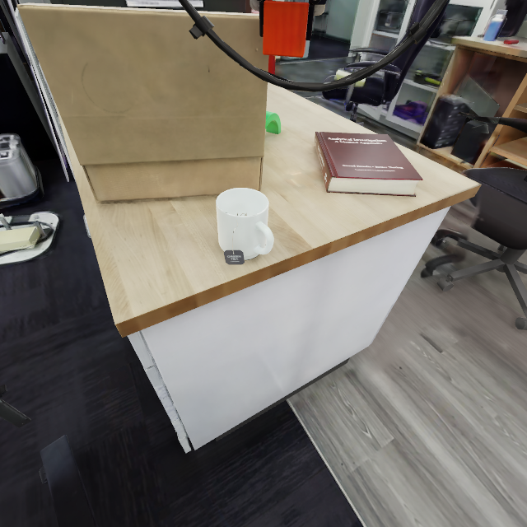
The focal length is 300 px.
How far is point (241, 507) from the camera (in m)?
0.938
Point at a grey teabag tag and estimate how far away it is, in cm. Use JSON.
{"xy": [236, 256], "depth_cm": 42.8}
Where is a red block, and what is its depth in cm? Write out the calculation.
Pixel: (292, 30)
Edge pixels: (263, 27), (306, 30)
Size in the image = sqrt((306 - 263)^2 + (30 - 27)^2) = 43 px
Actual size ≈ 5.1 cm
Depth = focal length * actual size / size in the image = 300 * 5.1 / 43 = 35.6 cm
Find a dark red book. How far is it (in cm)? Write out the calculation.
Pixel: (366, 161)
Edge pixels: (319, 161), (412, 166)
Size in the image = sqrt((412 - 319)^2 + (166 - 161)^2) = 93 px
Actual size ≈ 20.6 cm
Depth = focal length * actual size / size in the image = 300 * 20.6 / 93 = 66.5 cm
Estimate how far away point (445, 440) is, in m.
1.098
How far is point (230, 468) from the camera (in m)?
1.009
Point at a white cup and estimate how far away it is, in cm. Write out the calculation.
Pixel: (254, 228)
Edge pixels: (239, 187), (249, 260)
Size in the image = sqrt((249 - 239)^2 + (260 - 187)^2) = 74 px
Actual size ≈ 11.5 cm
Depth = focal length * actual size / size in the image = 300 * 11.5 / 74 = 46.6 cm
